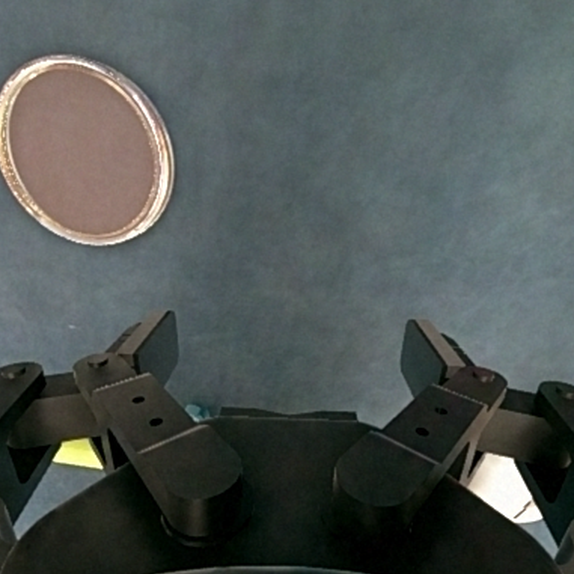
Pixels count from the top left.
The camera sees the surface at (428, 187) at a depth of 20.4cm.
In this image, the depth of the surface at (380, 192) is roughly 20.6cm.
Looking through the camera, the surface at (213, 311) is about 23.0cm away.
